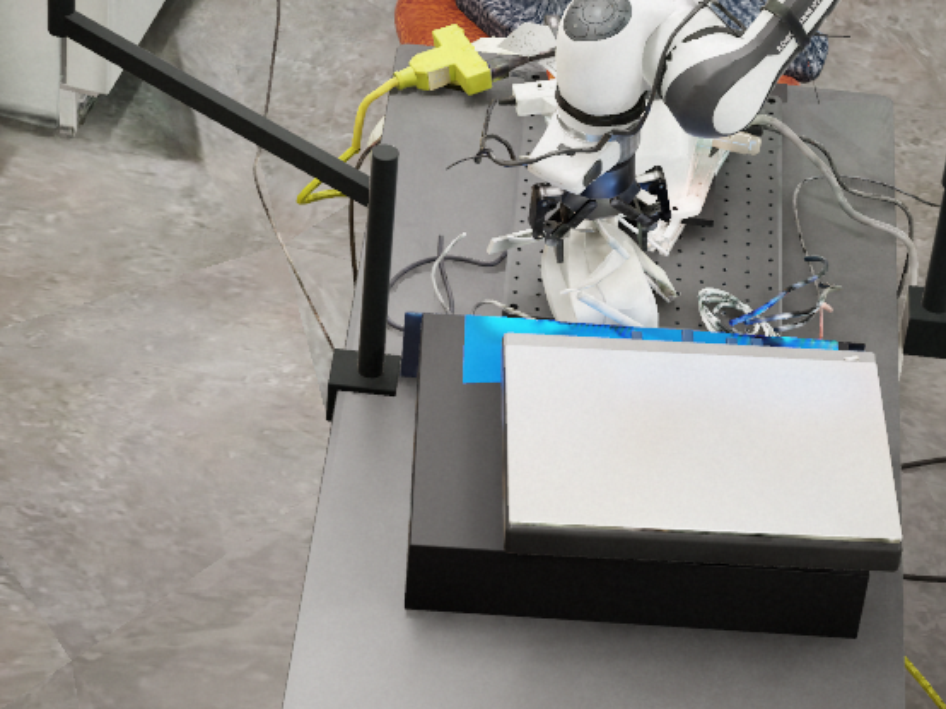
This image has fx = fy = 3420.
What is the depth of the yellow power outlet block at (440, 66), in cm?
407.9
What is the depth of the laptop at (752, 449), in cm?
339.3
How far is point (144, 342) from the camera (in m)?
4.794
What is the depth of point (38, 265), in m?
4.900
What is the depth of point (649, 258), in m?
3.786
